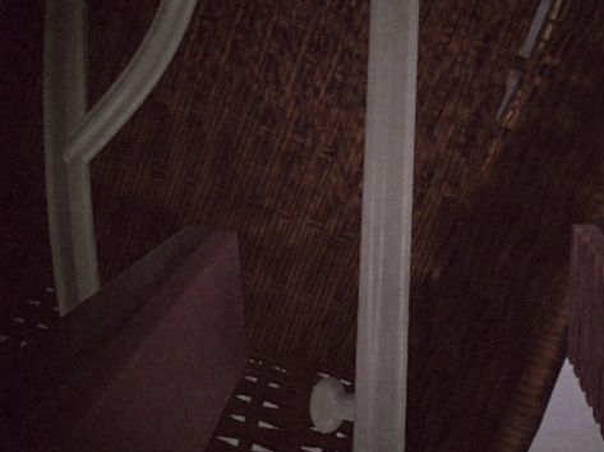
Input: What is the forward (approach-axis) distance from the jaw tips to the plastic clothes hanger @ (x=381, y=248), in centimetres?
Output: 4.2 cm
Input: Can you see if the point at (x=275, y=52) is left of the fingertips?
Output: yes
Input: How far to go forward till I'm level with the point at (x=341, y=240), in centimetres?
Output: 16.8 cm
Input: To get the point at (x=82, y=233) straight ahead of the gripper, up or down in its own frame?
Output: down
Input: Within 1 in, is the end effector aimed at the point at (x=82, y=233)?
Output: no
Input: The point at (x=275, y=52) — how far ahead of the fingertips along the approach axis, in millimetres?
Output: 166 mm
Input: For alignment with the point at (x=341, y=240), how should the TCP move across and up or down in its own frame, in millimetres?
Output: 25 mm to the left; 41 mm down
